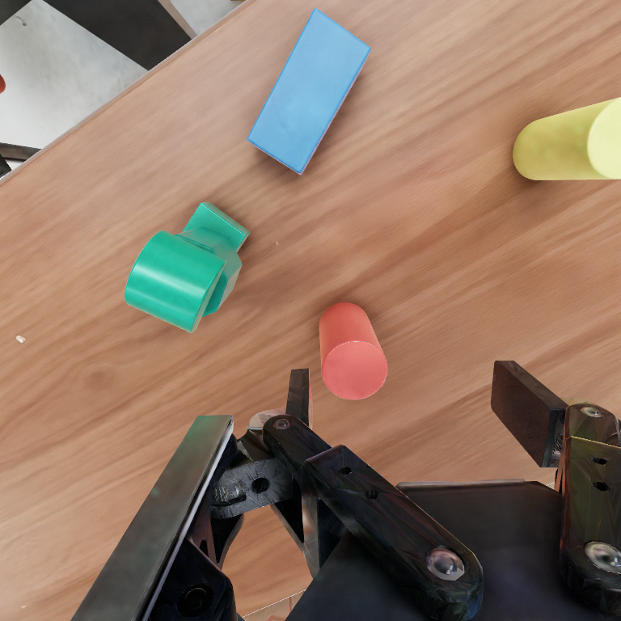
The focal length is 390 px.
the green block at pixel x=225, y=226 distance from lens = 0.203 m
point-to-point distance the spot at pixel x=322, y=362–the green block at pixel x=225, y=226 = 0.087 m
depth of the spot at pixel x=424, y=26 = 0.189 m
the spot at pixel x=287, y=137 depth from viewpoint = 0.178 m
